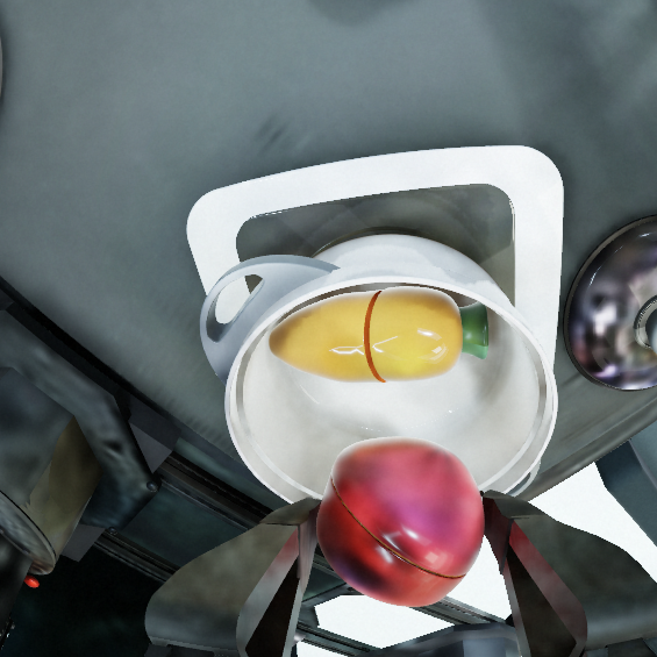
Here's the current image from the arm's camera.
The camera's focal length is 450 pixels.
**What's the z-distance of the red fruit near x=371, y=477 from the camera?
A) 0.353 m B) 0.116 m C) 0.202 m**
B)

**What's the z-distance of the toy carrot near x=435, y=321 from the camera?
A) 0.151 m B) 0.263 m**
A)

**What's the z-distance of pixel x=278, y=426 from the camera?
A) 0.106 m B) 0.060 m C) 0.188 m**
C)

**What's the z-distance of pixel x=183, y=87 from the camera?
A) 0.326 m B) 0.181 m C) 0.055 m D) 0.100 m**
B)

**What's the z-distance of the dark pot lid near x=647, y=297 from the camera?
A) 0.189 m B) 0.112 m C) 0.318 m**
A)

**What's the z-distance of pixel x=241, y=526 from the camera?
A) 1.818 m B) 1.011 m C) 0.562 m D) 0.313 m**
D)

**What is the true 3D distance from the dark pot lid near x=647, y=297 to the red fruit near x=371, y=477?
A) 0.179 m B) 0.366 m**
A)

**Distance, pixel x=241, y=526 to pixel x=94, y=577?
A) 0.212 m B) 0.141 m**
A)

